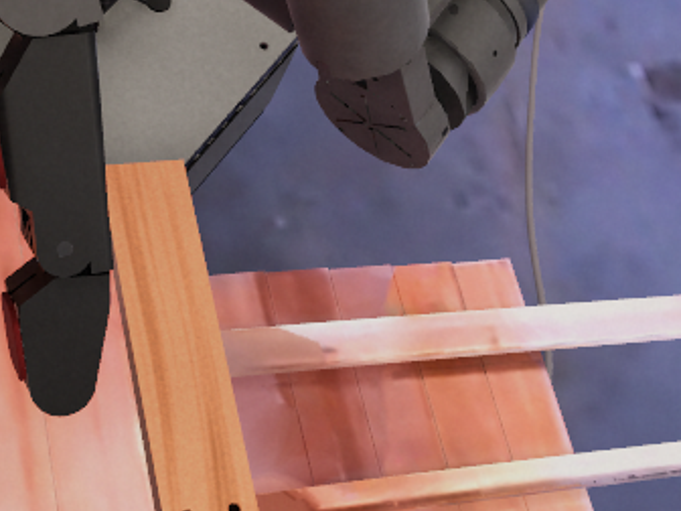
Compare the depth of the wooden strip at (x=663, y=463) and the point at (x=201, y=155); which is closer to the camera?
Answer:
The wooden strip at (x=663, y=463)
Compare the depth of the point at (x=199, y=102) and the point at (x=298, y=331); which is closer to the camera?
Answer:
The point at (x=298, y=331)
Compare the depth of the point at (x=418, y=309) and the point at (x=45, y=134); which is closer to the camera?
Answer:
The point at (x=45, y=134)
